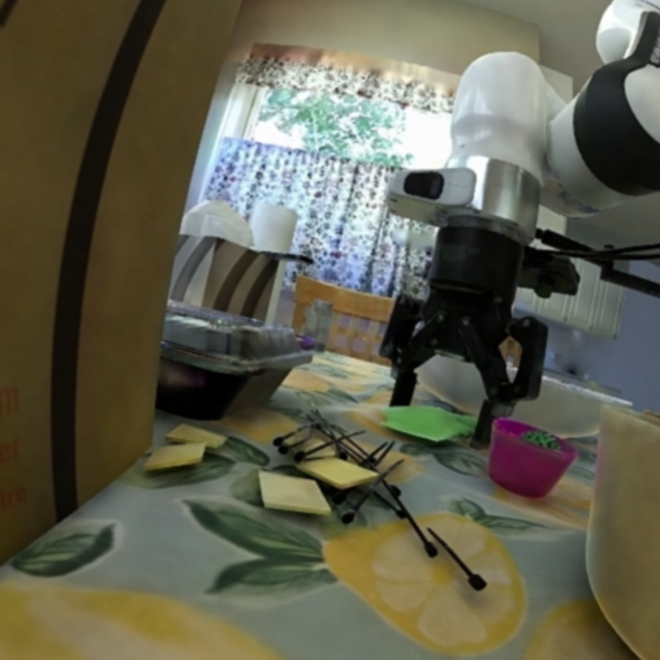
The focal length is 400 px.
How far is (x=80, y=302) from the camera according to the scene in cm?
9.1

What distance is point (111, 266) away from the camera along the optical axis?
104mm

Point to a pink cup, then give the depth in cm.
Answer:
(543, 467), 19.3 cm

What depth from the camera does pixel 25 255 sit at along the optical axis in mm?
68

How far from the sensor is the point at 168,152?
12.6cm

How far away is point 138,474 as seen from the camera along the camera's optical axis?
129mm

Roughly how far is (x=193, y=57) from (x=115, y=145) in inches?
2.40

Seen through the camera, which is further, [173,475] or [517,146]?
[517,146]

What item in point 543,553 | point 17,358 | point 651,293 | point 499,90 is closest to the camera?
point 17,358

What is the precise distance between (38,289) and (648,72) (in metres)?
0.386

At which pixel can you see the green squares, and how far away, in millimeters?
[415, 418], 300 millimeters

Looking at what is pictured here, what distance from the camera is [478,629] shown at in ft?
0.273

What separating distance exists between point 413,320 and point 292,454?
22.1cm

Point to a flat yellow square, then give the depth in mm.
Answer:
[341, 470], 164 mm

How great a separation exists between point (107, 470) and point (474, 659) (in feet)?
0.404

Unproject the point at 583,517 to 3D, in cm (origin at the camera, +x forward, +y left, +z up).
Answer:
(18.4, -15.0, -10.4)

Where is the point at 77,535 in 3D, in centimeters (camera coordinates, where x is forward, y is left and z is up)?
(8.3, 6.8, -5.5)

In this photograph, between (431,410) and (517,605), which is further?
(431,410)

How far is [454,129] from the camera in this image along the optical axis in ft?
1.020

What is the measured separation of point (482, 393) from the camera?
1.303 feet
